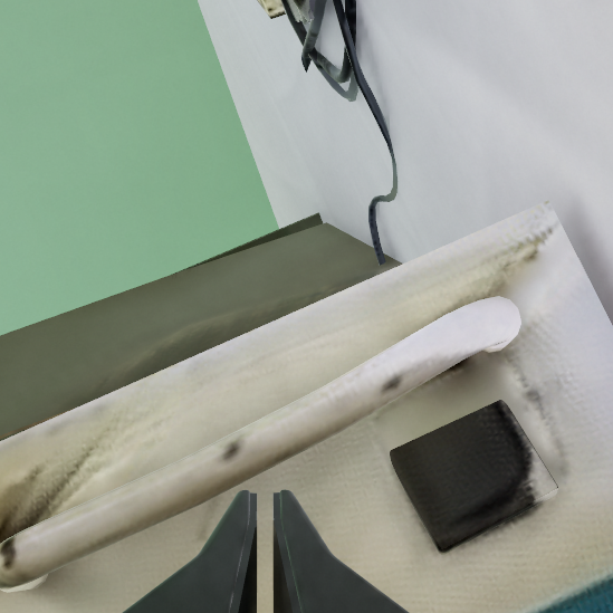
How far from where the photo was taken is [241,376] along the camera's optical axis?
10.66 inches

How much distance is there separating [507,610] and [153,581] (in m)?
0.067

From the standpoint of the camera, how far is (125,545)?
264 mm

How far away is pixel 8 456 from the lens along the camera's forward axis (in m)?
0.267

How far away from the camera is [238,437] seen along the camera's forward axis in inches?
9.54

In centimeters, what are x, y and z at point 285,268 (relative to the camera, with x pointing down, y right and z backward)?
(-1.6, -0.9, -58.4)

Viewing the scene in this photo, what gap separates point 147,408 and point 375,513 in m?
0.049

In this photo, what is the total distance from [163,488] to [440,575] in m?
0.059

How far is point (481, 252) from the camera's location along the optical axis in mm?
276

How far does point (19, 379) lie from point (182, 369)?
1.079 ft

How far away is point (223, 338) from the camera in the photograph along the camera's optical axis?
51.2 cm

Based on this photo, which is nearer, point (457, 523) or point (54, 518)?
point (54, 518)

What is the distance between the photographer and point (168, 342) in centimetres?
53.1

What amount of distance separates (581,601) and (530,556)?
1.2cm

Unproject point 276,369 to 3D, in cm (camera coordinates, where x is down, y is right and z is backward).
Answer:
(1.2, -0.6, -27.1)

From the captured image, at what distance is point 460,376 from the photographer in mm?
271

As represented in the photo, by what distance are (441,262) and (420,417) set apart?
3.1 cm

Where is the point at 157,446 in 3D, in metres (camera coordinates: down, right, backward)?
(0.027, -0.029, -0.268)

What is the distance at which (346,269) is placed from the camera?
53.1 cm
